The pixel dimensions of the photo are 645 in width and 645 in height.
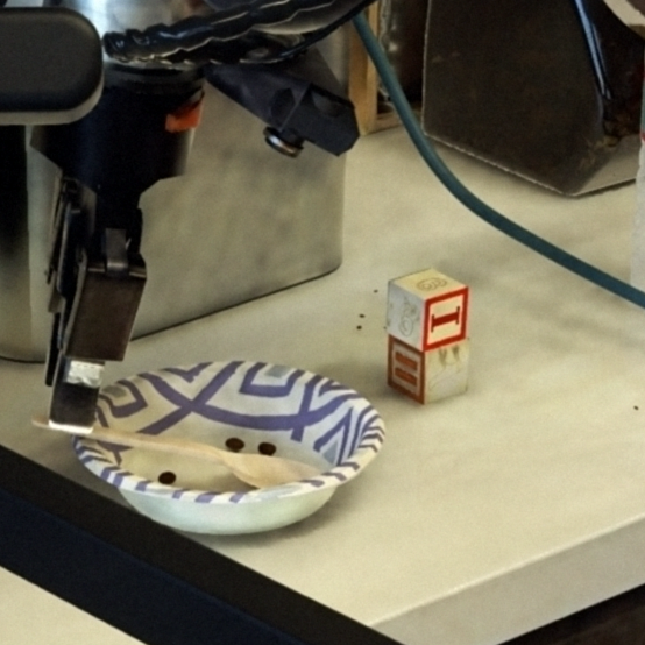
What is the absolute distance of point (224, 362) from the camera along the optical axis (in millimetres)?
1472

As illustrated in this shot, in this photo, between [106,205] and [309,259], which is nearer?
[106,205]

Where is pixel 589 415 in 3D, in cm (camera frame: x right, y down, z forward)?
(13.8, 4.8, 151.0)

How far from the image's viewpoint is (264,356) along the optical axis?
156.4cm

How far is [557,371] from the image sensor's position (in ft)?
5.107

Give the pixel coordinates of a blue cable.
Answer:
(573,266)

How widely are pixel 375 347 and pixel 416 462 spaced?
137 millimetres

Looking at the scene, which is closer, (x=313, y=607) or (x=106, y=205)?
(x=313, y=607)

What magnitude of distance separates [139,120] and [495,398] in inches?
12.43

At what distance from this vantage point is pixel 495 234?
5.671 feet

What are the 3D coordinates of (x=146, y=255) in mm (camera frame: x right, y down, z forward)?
(-95, -36, 1561)

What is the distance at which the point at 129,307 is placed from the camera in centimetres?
129.7

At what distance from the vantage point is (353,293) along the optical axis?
5.392 ft

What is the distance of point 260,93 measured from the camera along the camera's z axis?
1.286 metres

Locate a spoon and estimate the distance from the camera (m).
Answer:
(263, 476), 1.422 m

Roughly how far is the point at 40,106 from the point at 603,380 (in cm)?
77.4

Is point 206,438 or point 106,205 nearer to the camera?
point 106,205

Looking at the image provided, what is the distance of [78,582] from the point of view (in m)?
0.777

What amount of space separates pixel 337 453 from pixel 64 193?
0.197m
